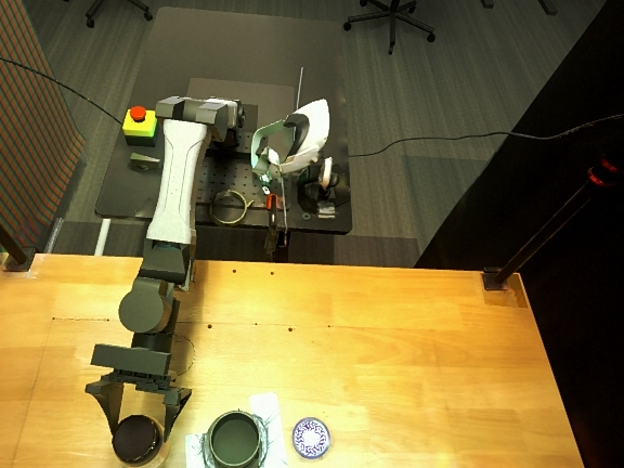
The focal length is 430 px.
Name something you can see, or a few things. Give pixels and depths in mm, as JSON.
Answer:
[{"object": "tape roll", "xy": [228, 224], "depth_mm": 988}, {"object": "white vr headset", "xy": [313, 142], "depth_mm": 892}]

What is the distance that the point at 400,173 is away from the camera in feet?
7.681

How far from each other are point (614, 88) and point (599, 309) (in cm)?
38.9

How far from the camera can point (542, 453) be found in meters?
0.801

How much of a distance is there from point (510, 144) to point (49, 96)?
1.648 metres

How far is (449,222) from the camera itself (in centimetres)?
131.5

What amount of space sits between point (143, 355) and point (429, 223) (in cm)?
183.9

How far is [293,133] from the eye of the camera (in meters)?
1.201

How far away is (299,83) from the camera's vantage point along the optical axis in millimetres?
1319

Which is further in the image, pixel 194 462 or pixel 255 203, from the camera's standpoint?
pixel 255 203

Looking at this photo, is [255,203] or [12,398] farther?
[255,203]

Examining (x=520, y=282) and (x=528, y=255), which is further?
(x=520, y=282)

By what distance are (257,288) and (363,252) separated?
1.177 metres

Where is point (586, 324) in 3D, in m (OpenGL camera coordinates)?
(0.516, -0.171, -0.852)

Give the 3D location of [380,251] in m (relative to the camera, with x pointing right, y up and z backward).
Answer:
(0.317, -0.083, -2.044)

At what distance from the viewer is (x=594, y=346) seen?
83.1cm

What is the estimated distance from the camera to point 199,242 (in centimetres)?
194.1

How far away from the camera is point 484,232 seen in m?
1.170
